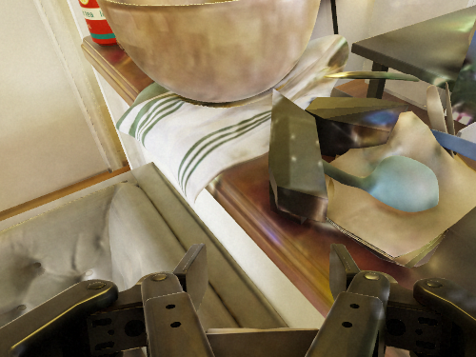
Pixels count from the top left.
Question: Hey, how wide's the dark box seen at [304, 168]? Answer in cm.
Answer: It's about 4.7 centimetres across.

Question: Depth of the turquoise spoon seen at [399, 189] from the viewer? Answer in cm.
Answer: Close to 30.8 centimetres.

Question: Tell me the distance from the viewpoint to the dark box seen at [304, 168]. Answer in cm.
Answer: 29.4 centimetres.

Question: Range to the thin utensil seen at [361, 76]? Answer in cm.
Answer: It's about 41.9 centimetres away.

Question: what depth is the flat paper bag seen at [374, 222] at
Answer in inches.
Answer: Its depth is about 11.5 inches.

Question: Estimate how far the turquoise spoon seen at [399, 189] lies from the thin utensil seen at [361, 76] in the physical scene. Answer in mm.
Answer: About 182 millimetres, straight-line.

